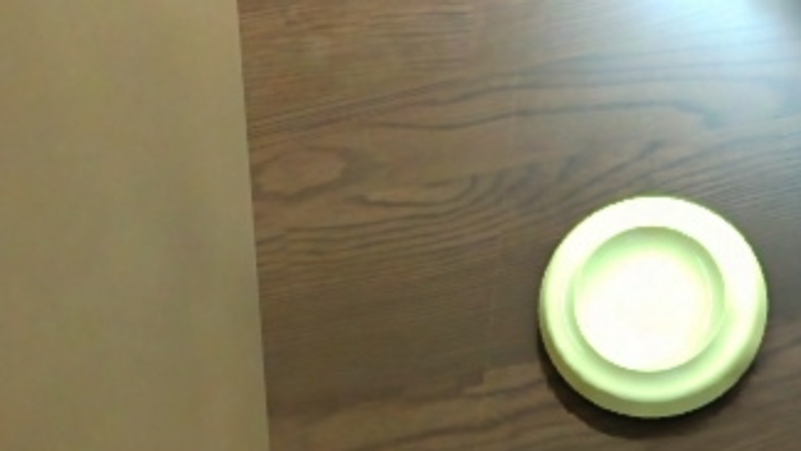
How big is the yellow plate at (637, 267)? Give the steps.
Actual span ≈ 17.9 cm
Edge pixels: (540, 306), (766, 306)
Span in the image = 766 − 540 = 226 px
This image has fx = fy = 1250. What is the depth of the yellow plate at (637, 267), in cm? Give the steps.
Depth = focal length × actual span ÷ span in the image = 1250 × 17.9 ÷ 226 = 99.0 cm
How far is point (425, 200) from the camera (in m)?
1.09
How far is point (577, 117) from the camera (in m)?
1.09
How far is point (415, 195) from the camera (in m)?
1.09
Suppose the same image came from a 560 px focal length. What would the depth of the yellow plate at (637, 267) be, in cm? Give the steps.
Depth = focal length × actual span ÷ span in the image = 560 × 17.9 ÷ 226 = 44.4 cm
